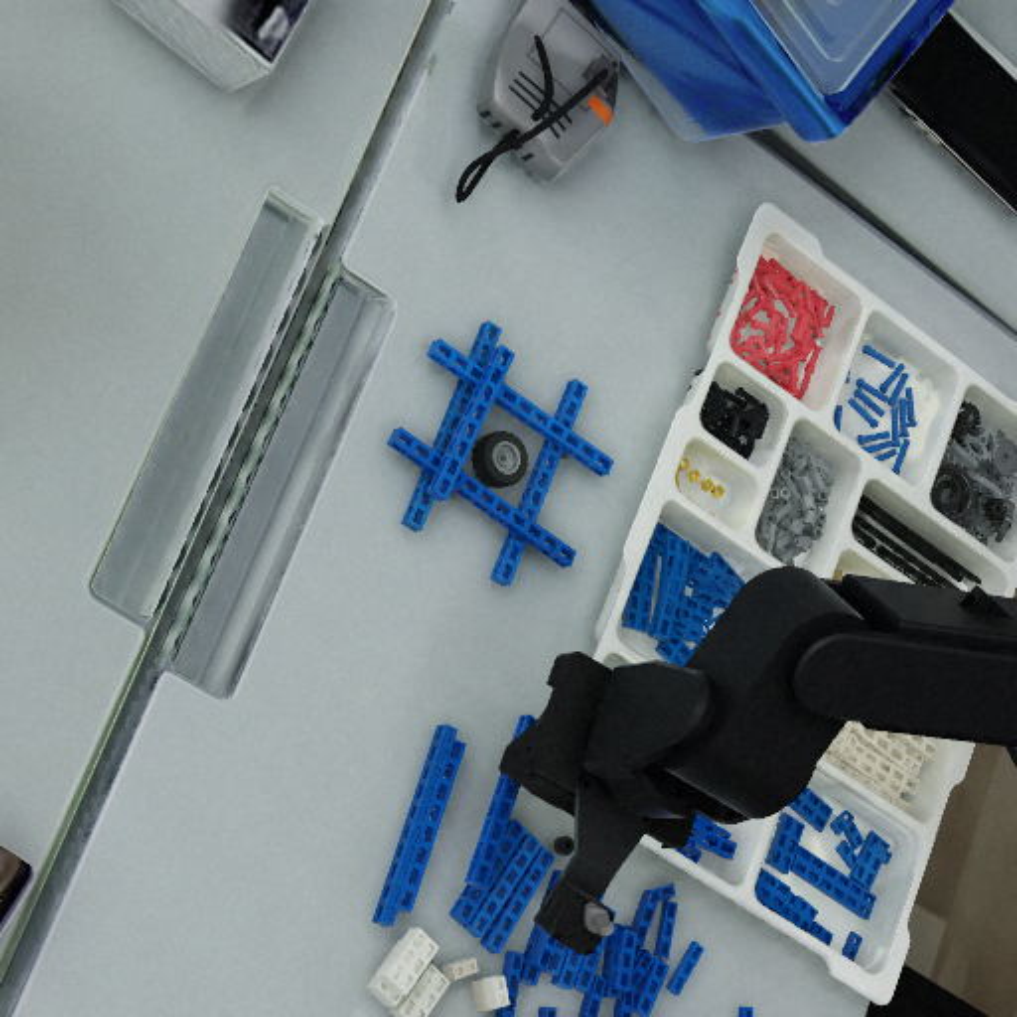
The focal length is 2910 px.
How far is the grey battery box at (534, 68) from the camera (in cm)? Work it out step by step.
Actual span: about 8.1 cm
Edge pixels: (498, 31), (599, 136)
Span in pixels = sqrt((599 - 498)^2 + (136 - 31)^2) = 146 px
Depth = focal length * actual span / span in pixels = 2910 * 8.1 / 146 = 161.4 cm
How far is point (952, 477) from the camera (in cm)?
176.0
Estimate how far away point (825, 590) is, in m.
1.375
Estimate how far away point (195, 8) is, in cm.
147.5
